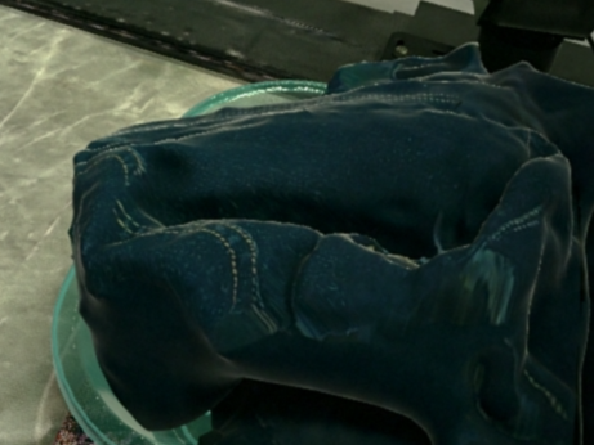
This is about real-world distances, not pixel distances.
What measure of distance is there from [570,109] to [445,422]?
0.619 feet

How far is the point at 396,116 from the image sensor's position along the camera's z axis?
1.096 feet

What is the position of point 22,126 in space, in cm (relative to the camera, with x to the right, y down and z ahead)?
(-19.0, -6.7, 54.5)

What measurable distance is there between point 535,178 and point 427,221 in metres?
0.048

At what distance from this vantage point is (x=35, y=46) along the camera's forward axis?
1.982 feet

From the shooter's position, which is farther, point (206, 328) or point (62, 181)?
point (62, 181)

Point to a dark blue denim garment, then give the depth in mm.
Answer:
(433,252), 312 mm

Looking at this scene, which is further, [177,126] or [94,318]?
[177,126]

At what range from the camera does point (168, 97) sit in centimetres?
58.1

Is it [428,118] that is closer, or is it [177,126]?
[428,118]

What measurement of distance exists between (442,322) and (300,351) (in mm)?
53

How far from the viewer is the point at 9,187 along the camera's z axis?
50.8 centimetres

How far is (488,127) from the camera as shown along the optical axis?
13.50 inches

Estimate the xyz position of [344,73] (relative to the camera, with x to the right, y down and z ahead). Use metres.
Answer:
(0.029, -0.091, 0.468)

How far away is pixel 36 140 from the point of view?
538mm

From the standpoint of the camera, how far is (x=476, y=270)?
27.1cm

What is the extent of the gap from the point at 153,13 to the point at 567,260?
0.443 meters

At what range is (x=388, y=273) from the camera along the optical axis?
0.279m
